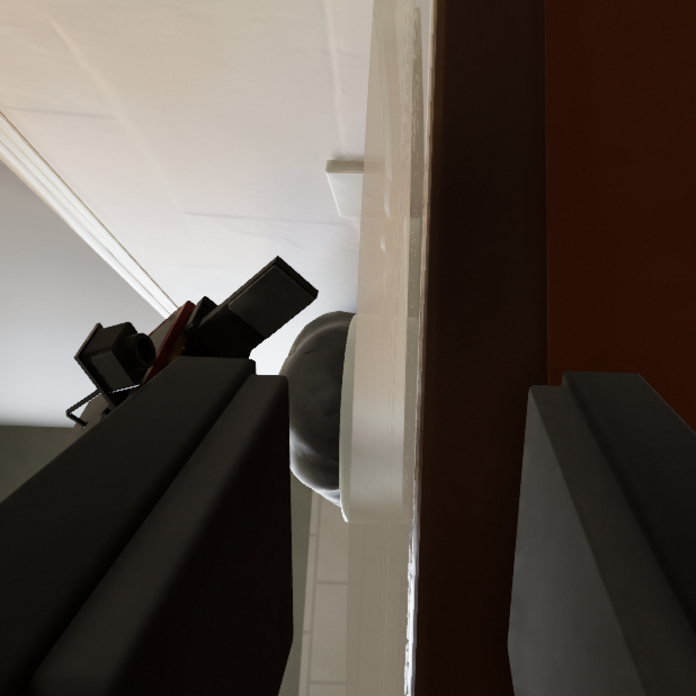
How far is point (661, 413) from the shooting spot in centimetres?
5.0

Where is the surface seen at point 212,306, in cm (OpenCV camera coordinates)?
(-7.3, -2.2, 41.4)

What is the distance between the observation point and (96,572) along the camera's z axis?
0.111 ft

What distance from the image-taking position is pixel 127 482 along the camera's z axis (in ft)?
0.136

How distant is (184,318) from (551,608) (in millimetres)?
384

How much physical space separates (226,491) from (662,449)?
0.027 meters

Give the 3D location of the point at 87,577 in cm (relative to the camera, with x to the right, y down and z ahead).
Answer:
(-1.1, 1.0, 3.3)

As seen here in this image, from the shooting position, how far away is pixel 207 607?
0.133 ft

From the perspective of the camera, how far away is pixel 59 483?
0.042 metres

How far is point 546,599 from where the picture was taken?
1.88 inches

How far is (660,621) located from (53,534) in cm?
2.8

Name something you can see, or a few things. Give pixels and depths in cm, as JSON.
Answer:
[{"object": "clear acrylic globe plate", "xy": [369, 692], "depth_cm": 3.6}]

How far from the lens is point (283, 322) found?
0.383 m

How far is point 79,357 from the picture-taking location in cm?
34.6
